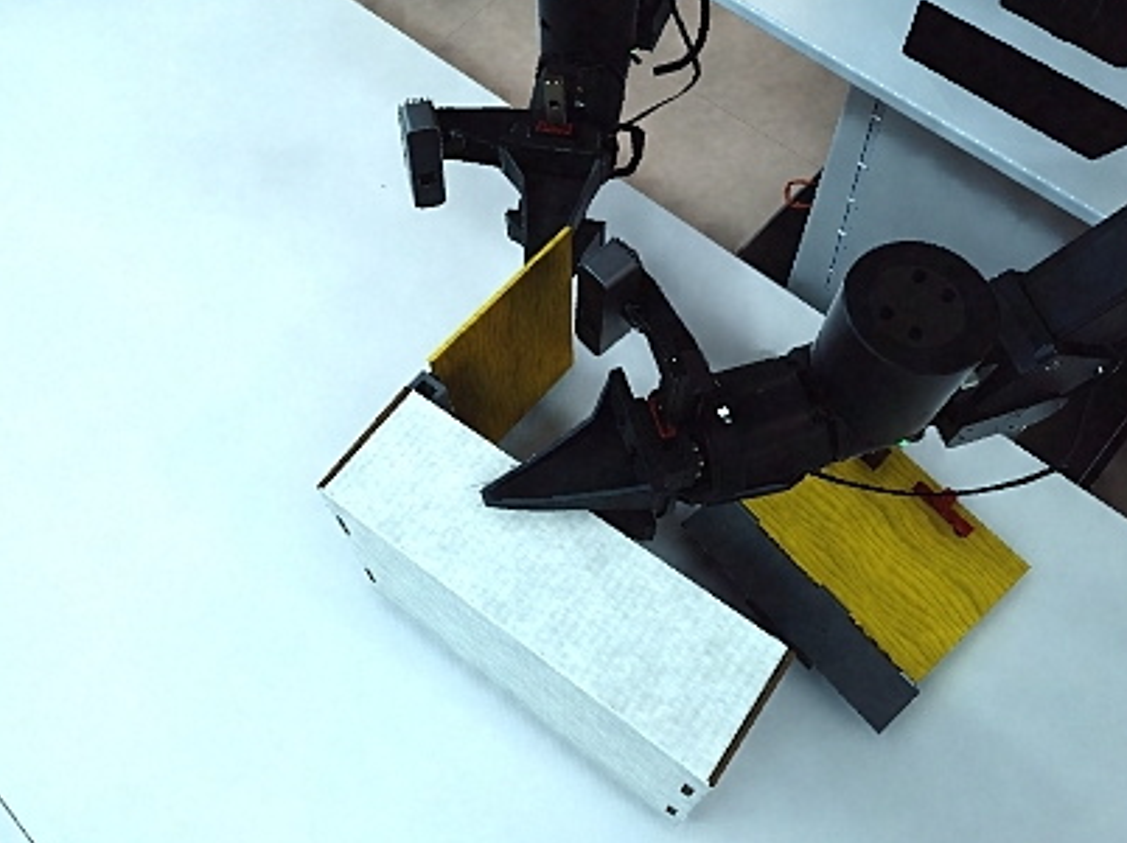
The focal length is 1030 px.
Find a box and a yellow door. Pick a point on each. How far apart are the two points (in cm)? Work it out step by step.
Box: at (691, 667), depth ~ 42.2 cm
Yellow door: at (483, 393), depth ~ 57.9 cm
Gap in the image plane ~ 13.7 cm
Depth gap = 57.9 - 42.2 = 15.7 cm
Straight-line distance = sqrt(gap in the image plane**2 + depth gap**2) = sqrt(13.7**2 + 15.7**2) = 20.8 cm
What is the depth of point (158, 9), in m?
0.865
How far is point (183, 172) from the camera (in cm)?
77.6
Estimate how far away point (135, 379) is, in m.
0.688
